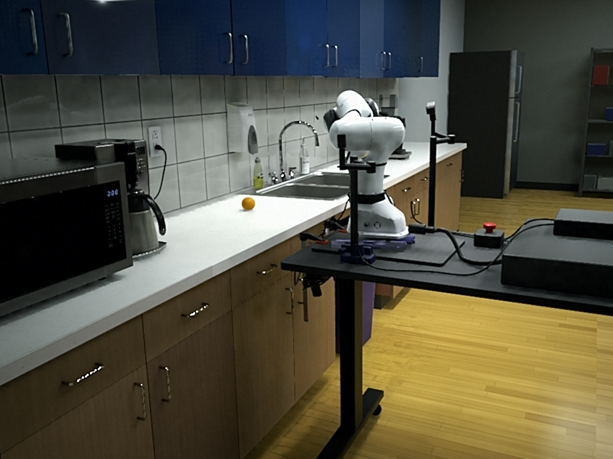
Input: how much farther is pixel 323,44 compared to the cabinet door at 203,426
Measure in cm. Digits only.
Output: 107
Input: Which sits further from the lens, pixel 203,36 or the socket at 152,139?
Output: socket at 152,139
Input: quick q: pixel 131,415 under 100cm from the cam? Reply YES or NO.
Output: NO
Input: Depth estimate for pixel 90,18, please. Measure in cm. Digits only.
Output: 161
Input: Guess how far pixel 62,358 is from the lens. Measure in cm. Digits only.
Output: 134
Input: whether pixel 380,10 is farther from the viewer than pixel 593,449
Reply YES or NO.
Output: YES
